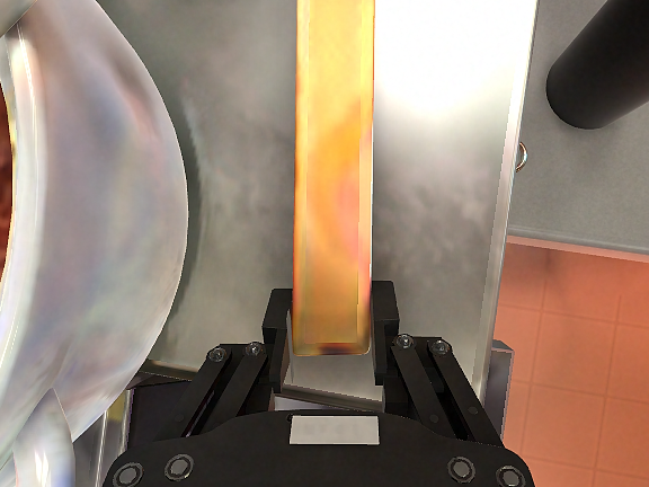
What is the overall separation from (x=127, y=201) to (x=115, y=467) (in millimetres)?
60

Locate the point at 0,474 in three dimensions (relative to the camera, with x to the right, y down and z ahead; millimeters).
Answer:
(-70, 50, 107)

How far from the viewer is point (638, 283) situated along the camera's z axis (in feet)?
3.014

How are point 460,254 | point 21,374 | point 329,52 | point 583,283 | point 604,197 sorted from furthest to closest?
point 583,283 → point 604,197 → point 460,254 → point 329,52 → point 21,374

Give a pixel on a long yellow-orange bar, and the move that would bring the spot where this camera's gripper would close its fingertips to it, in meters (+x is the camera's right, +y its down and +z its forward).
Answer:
(326, 302), offset (-0.002, -0.001, -0.009)

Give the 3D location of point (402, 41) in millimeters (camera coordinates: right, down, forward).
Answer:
(32, -83, 193)

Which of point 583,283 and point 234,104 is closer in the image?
point 234,104

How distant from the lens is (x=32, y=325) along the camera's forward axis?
0.084 metres

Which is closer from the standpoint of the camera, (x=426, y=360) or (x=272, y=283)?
(x=426, y=360)

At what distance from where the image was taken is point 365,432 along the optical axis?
10.7 cm

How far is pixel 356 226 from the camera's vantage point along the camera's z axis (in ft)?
0.506

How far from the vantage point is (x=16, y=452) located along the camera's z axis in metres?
0.096

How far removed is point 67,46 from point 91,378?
0.254 feet

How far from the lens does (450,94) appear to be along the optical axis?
0.190 meters

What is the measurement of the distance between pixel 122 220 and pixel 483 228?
0.435 ft

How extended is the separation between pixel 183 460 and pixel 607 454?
3.551ft

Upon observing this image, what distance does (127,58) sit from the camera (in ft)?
0.450

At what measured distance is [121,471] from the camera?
0.335 ft
